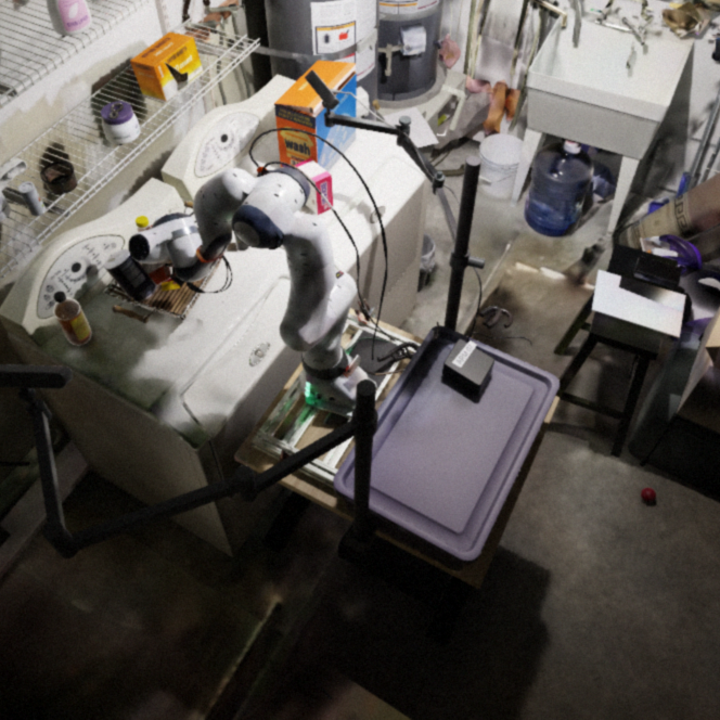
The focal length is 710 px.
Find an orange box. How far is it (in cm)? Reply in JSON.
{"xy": [174, 73], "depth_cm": 219.7}
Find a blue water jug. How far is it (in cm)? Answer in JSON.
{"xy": [553, 169], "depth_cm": 330.6}
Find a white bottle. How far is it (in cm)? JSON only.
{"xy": [64, 18], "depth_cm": 173.9}
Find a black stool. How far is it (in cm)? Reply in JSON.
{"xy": [628, 333], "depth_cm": 235.8}
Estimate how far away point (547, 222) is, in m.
3.502
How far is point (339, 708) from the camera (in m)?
2.261
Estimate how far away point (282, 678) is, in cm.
231.6
